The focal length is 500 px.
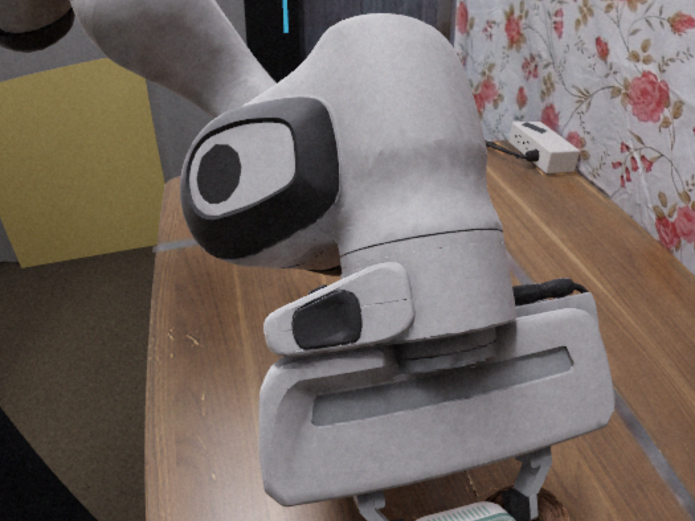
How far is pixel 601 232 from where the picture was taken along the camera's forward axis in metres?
0.700

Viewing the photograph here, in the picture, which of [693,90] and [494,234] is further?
[693,90]

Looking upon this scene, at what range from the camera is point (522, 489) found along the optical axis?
0.255 m

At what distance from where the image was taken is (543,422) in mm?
244

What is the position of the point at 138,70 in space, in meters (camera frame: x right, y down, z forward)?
(-0.175, -0.157, 0.371)

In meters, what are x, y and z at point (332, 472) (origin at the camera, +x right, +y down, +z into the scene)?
(-0.007, 0.102, 0.226)

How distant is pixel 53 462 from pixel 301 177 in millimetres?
1519

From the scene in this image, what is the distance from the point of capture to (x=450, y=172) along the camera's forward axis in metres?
0.230

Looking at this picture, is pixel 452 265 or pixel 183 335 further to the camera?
pixel 183 335

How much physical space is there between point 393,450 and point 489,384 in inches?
2.35

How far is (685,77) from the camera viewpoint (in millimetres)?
557

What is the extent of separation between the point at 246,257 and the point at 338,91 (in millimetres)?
100

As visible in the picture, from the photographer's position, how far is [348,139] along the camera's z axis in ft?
0.782

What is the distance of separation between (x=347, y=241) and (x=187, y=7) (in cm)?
24.6

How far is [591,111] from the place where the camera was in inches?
30.48

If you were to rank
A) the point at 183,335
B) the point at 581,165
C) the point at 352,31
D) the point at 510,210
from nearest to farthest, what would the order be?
the point at 352,31, the point at 183,335, the point at 510,210, the point at 581,165

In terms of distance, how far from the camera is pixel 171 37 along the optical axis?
352mm
